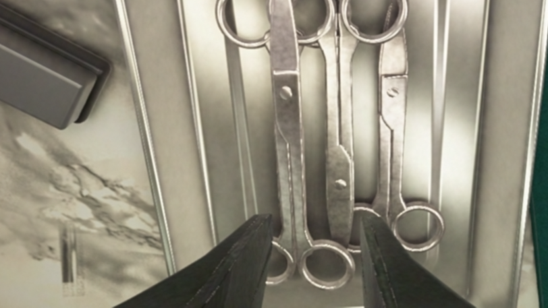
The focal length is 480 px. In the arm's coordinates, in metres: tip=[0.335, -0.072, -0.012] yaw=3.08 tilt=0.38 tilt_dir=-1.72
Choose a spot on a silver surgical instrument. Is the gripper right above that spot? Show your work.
Silver surgical instrument: pixel (383, 202)
Spot straight below the gripper: (318, 111)
Error right in the image ≈ 0.029 m
Error up in the image ≈ -0.044 m
Image right, in the arm's axes = (cos(yaw), sin(yaw)) = (cos(3.08), sin(3.08)) = (-0.998, 0.062)
Image up, in the arm's axes = (-sin(yaw), cos(yaw)) = (-0.062, -0.998)
Move = error right * image right + error up * image up = 0.029 * (-0.998, 0.062) + (-0.044) * (-0.062, -0.998) = (-0.026, 0.046) m
Goal = tip + move = (0.335, -0.072) + (-0.026, 0.046) = (0.309, -0.026) m
Length of the move = sqrt((-0.026)^2 + 0.046^2) = 0.053 m
Lined up (within 0.02 m)? 0.053 >= 0.02, so no
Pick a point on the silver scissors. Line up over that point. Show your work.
Silver scissors: pixel (249, 45)
Spot straight below the gripper: (318, 111)
Error right in the image ≈ -0.028 m
Error up in the image ≈ 0.031 m
Image right, in the arm's axes = (cos(yaw), sin(yaw)) = (cos(3.08), sin(3.08)) = (-0.998, 0.062)
Image up, in the arm's axes = (-sin(yaw), cos(yaw)) = (-0.062, -0.998)
Move = error right * image right + error up * image up = -0.028 * (-0.998, 0.062) + 0.031 * (-0.062, -0.998) = (0.026, -0.033) m
Goal = tip + move = (0.335, -0.072) + (0.026, -0.033) = (0.361, -0.105) m
Length of the move = sqrt(0.026^2 + (-0.033)^2) = 0.042 m
Lined up before the move (within 0.02 m)? 0.042 >= 0.02, so no
